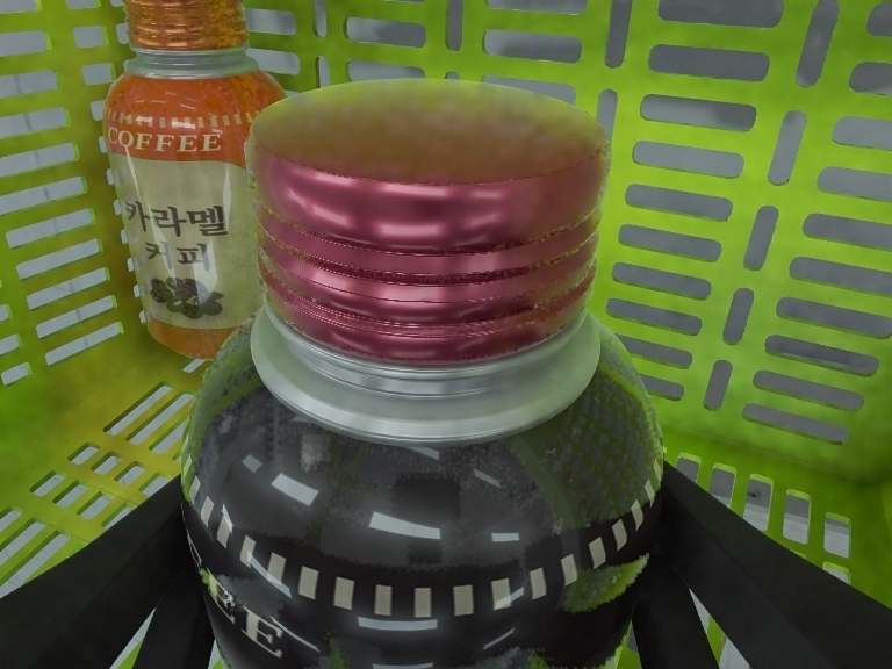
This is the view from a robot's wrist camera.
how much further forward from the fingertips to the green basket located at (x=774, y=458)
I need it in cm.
9 cm.
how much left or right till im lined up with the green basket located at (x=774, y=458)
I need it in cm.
Right 12 cm.
